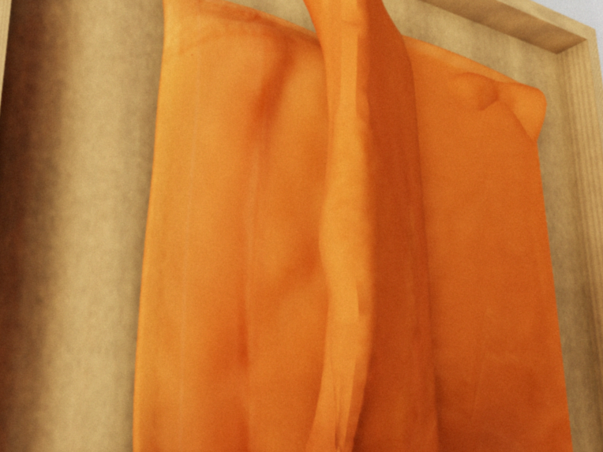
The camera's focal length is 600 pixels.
> From where the camera sits, does the spot at pixel [485, 129] lie nearer than the spot at pixel [91, 233]? Answer yes or no.
no
> Compare the depth of the spot at pixel [200, 207] and the spot at pixel [572, 200]; which is closer to the camera?
the spot at pixel [200, 207]
> How far away from the viewer does the spot at pixel [470, 225] sit?
roughly 22.0 cm
